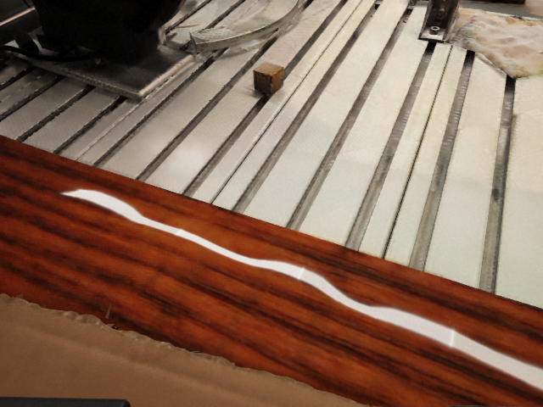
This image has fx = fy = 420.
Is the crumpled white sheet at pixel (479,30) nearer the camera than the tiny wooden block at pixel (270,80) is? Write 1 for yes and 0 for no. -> 0
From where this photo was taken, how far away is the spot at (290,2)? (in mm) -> Approx. 491 mm.
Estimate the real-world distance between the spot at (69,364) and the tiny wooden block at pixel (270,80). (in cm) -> Approx. 26.7 cm.
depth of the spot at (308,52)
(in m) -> Approx. 0.432 m.
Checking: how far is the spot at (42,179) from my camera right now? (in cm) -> Approx. 30.7 cm.
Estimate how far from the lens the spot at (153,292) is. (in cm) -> Approx. 24.0 cm.
